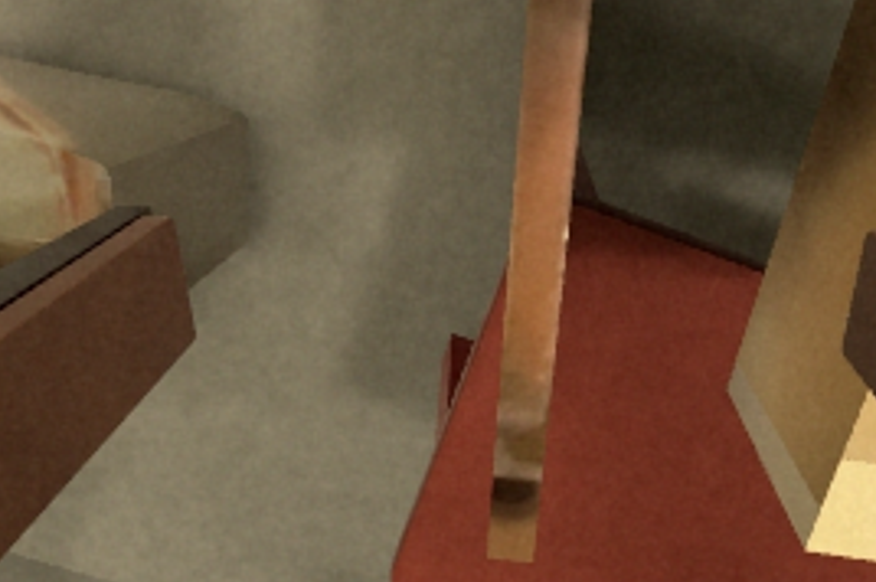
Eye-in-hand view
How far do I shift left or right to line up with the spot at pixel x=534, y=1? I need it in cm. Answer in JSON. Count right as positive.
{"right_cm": 0.1}
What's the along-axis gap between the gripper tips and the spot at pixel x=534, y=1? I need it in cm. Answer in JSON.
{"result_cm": 11.1}
